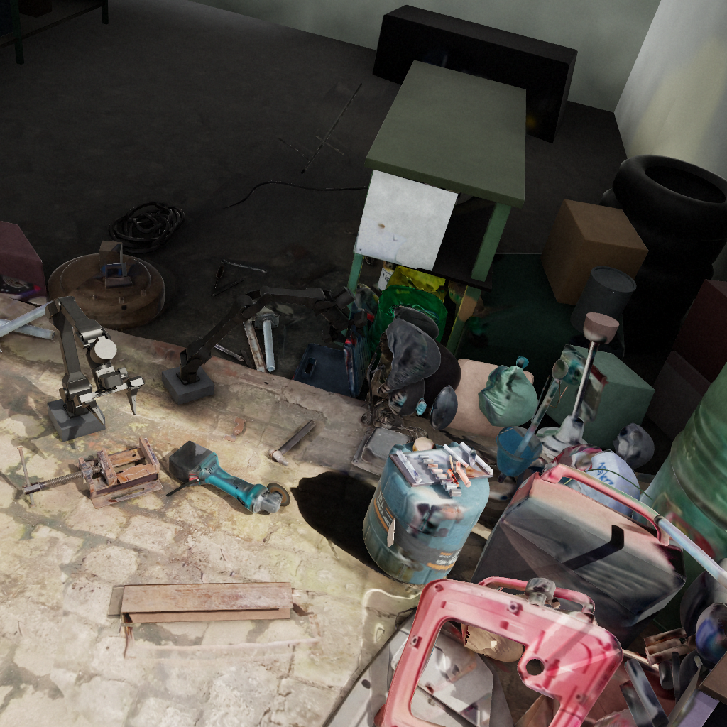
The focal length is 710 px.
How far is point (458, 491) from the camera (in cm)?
190.9
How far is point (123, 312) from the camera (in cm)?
281.3
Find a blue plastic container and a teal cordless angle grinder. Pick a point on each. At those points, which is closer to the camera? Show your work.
Blue plastic container: at (428, 532), depth ≈ 196.2 cm
Teal cordless angle grinder: at (184, 461), depth ≈ 225.1 cm
Compare the depths: 196.2 < 225.1
Closer: blue plastic container
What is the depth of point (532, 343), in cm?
275.0
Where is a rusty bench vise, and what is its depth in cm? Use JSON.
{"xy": [99, 464], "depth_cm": 219.3}
